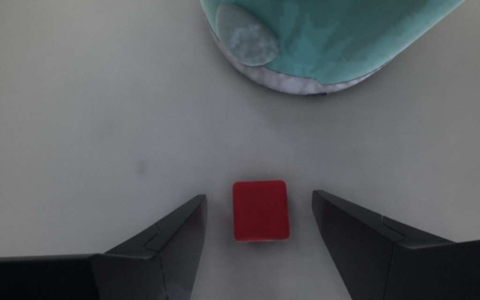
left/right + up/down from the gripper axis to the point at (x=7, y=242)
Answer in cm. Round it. left 14, down 3
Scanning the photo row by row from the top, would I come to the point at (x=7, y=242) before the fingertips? No.
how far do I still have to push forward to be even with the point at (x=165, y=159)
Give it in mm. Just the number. 27
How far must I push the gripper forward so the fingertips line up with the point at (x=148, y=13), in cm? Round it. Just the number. 7
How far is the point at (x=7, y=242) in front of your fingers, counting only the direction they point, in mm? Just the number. 7
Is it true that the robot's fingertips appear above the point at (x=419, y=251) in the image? Yes.
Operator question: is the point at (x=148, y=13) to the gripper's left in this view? Yes.
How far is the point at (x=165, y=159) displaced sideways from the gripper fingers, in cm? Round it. left 5
